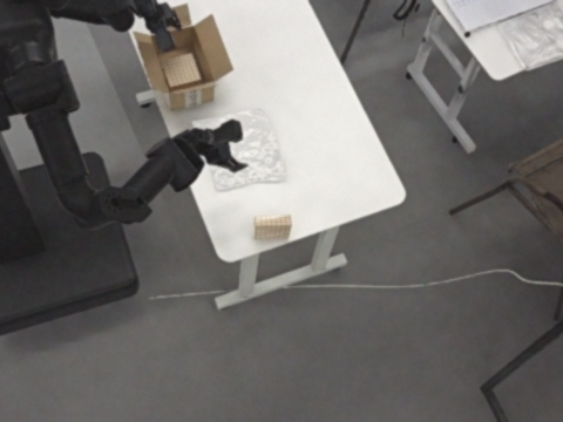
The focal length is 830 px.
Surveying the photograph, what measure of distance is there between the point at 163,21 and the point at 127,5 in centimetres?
13.1

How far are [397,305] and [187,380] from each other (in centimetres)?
84.1

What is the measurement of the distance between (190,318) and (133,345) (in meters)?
0.231

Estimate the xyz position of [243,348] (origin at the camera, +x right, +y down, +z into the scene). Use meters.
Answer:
(-0.141, 0.508, 3.057)

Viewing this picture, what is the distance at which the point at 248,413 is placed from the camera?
2957 millimetres

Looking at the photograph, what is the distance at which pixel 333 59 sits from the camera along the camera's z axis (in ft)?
8.780

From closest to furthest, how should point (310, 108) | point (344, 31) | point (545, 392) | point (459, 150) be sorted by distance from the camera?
point (310, 108) < point (545, 392) < point (459, 150) < point (344, 31)

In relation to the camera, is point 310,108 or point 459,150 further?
point 459,150

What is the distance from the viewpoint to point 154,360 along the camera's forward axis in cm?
301.5

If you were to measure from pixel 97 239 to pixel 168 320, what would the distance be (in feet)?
1.328

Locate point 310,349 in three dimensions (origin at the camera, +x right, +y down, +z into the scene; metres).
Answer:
(0.106, 0.515, 3.073)

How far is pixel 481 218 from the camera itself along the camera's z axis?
335.7 centimetres

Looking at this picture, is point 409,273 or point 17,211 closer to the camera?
point 17,211

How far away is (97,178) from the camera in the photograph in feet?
10.042

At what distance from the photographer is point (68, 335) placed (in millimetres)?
3032

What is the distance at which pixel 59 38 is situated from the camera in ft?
11.779

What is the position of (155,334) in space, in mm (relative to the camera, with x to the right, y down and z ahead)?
(-465, 456, 3056)

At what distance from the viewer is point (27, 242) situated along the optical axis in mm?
2809

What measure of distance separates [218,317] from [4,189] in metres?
0.986

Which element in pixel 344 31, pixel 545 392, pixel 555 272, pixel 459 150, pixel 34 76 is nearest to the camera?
pixel 34 76

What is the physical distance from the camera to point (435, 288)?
3.212m

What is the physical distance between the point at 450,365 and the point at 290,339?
0.605 m

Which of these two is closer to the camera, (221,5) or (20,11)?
(20,11)
